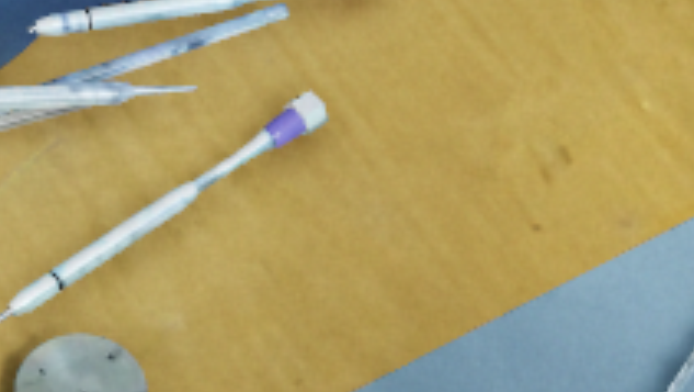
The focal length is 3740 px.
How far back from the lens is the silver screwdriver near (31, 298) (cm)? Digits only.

83.6

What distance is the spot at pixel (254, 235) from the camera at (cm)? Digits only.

85.7

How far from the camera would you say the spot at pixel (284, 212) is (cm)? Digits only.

86.2

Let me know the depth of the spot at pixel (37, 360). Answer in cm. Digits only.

81.9

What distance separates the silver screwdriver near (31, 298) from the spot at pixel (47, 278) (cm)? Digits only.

0.6

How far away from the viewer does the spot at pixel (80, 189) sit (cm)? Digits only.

86.0

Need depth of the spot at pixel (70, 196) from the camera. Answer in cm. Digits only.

85.9

